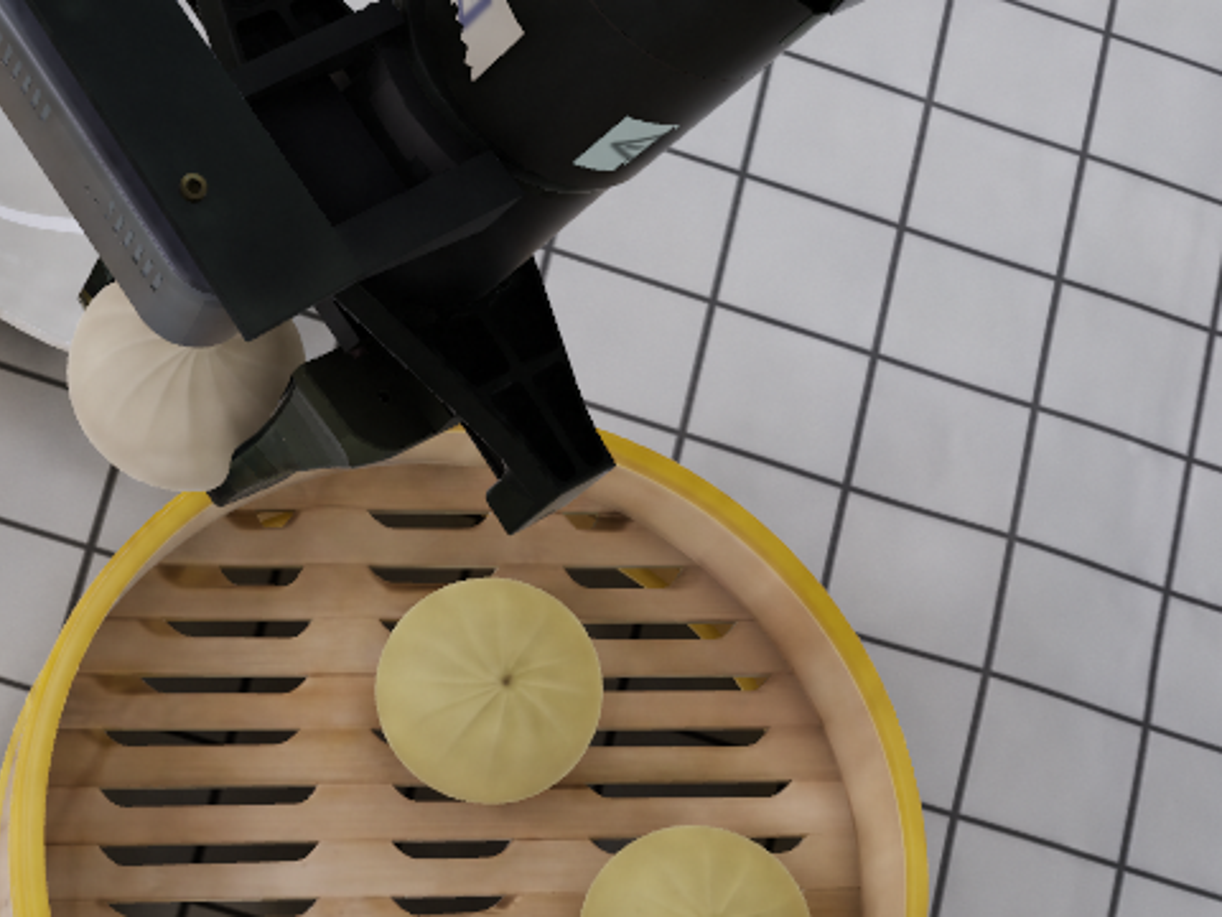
Measured across, the yellow steamed bun seen at (505, 681) comes to 5cm.
The camera depth at the yellow steamed bun seen at (505, 681) is 76cm.
